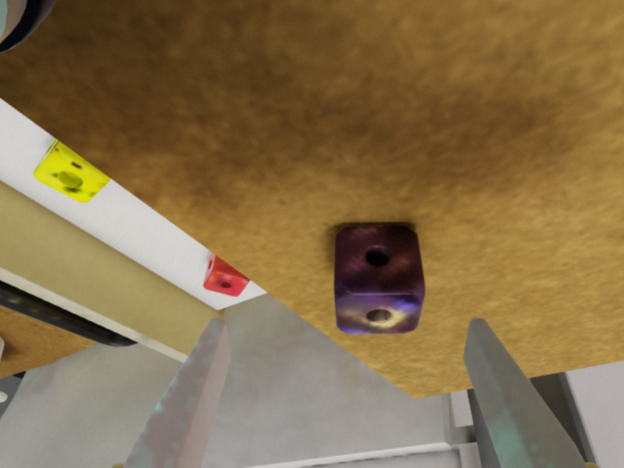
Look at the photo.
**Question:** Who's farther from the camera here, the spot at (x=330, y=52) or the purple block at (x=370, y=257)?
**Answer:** The purple block at (x=370, y=257) lies farther out.

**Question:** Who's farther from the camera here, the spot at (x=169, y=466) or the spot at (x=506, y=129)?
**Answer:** The spot at (x=506, y=129) lies farther out.

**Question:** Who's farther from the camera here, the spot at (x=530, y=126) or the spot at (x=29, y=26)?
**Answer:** The spot at (x=530, y=126) lies farther out.

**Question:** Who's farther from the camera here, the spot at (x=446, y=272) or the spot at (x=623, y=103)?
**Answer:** The spot at (x=446, y=272) lies farther out.

